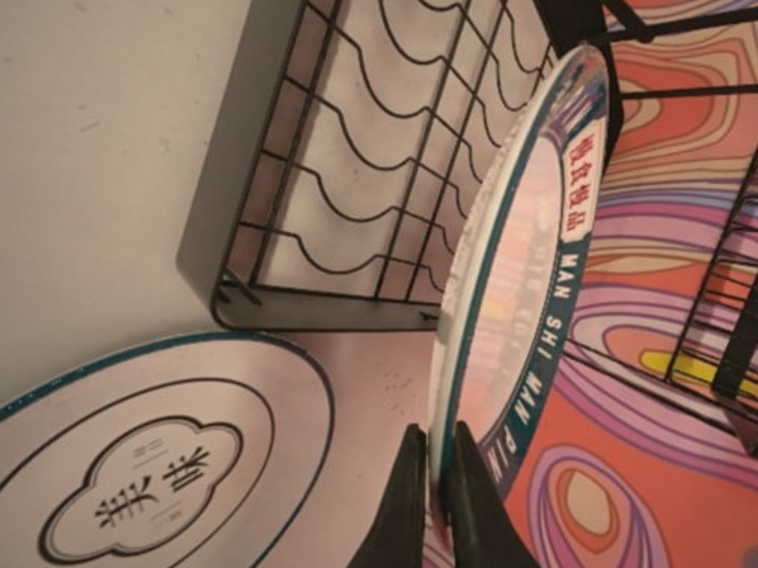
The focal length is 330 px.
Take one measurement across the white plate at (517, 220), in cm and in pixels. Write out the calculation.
Real size ≈ 13.5 cm
Opposite edges: (441, 550), (578, 46)
Size in pixels = √((578 − 441)² + (550 − 46)²) = 522 px
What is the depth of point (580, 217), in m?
0.208
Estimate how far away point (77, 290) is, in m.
0.139
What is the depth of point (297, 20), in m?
0.104
